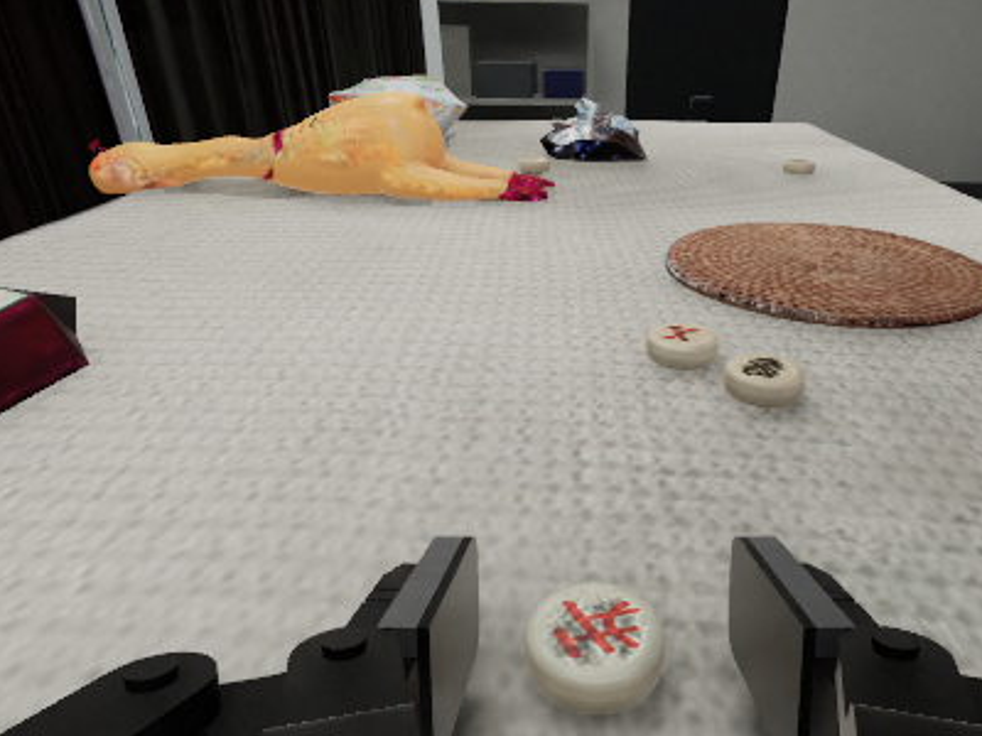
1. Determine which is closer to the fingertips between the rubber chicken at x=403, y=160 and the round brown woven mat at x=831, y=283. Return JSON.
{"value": "round brown woven mat"}
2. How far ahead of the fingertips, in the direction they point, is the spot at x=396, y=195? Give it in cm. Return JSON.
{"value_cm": 37.8}
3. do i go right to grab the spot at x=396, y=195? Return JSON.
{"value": false}
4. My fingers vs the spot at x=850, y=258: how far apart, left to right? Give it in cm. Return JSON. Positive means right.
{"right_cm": 13.4}
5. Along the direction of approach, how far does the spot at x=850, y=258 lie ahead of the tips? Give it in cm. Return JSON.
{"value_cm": 24.3}
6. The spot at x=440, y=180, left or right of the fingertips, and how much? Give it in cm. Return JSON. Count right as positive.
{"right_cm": -9.7}
